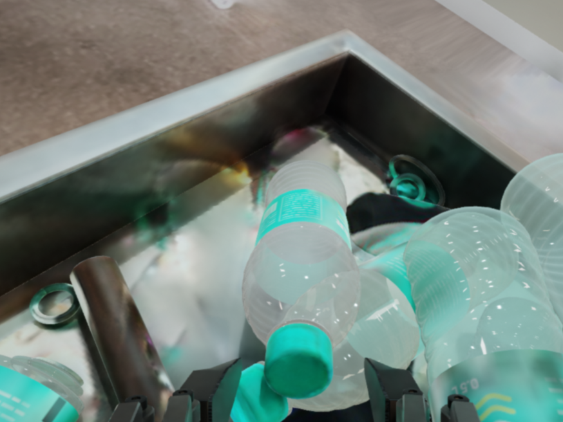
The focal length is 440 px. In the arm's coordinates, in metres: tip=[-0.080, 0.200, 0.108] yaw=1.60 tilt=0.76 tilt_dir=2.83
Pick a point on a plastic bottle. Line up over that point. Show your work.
Plastic bottle: at (298, 251)
Spot straight below the gripper: (297, 371)
Error right in the picture ≈ -0.005 m
Error up in the picture ≈ 0.057 m
Picture right, in the arm's axes = (cos(yaw), sin(yaw)) = (cos(1.60), sin(1.60)) = (-0.029, 1.000)
Picture up, in the arm's axes = (-sin(yaw), cos(yaw)) = (-1.000, -0.029)
Move = error right * picture right + error up * picture up = -0.005 * (-0.029, 1.000) + 0.057 * (-1.000, -0.029) = (-0.057, -0.007) m
Goal = tip + move = (-0.080, 0.200) + (-0.057, -0.007) = (-0.137, 0.193) m
Length of the move = sqrt((-0.057)^2 + (-0.007)^2) = 0.057 m
Lined up to begin with (within 0.02 m)? 0.057 >= 0.02, so no
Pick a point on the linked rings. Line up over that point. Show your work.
Linked rings: at (397, 180)
Spot straight below the gripper: (297, 371)
Error right in the picture ≈ 0.123 m
Error up in the picture ≈ 0.237 m
Picture right, in the arm's axes = (cos(yaw), sin(yaw)) = (cos(1.60), sin(1.60)) = (-0.029, 1.000)
Picture up, in the arm's axes = (-sin(yaw), cos(yaw)) = (-1.000, -0.029)
Move = error right * picture right + error up * picture up = 0.123 * (-0.029, 1.000) + 0.237 * (-1.000, -0.029) = (-0.241, 0.116) m
Goal = tip + move = (-0.080, 0.200) + (-0.241, 0.116) = (-0.321, 0.316) m
Length of the move = sqrt((-0.241)^2 + 0.116^2) = 0.267 m
Lined up to begin with (within 0.02 m)? 0.267 >= 0.02, so no
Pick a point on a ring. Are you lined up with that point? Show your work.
Ring: at (70, 313)
Spot straight below the gripper: (297, 371)
Error right in the picture ≈ -0.125 m
Error up in the picture ≈ 0.057 m
Picture right, in the arm's axes = (cos(yaw), sin(yaw)) = (cos(1.60), sin(1.60)) = (-0.029, 1.000)
Picture up, in the arm's axes = (-sin(yaw), cos(yaw)) = (-1.000, -0.029)
Move = error right * picture right + error up * picture up = -0.125 * (-0.029, 1.000) + 0.057 * (-1.000, -0.029) = (-0.053, -0.127) m
Goal = tip + move = (-0.080, 0.200) + (-0.053, -0.127) = (-0.133, 0.073) m
Length of the move = sqrt((-0.053)^2 + (-0.127)^2) = 0.138 m
Lined up (within 0.02 m)? 0.138 >= 0.02, so no
